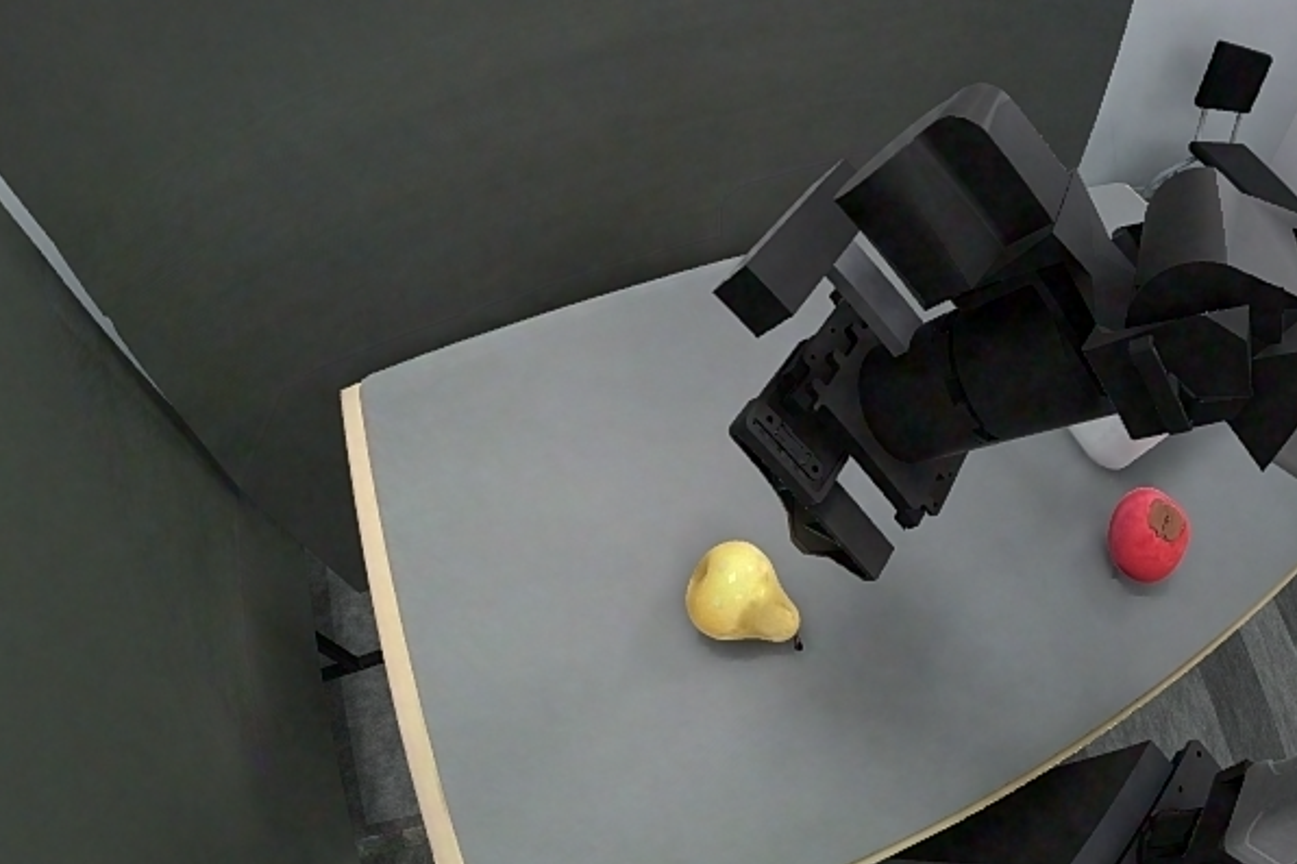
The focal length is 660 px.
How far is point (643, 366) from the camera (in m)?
0.637
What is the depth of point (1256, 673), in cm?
99.7
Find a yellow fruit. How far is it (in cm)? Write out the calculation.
Position in the image: (754, 608)
Edge pixels: (741, 639), (754, 546)
Span in pixels = √((754 − 741)² + (639 − 546)²) = 94 px
Physical span ≈ 6.8 cm
Depth = focal length × physical span / span in pixels = 660 × 6.8 / 94 = 47.7 cm
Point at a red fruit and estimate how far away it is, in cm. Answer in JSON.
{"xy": [1160, 536], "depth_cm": 41.3}
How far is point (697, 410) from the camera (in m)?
0.606
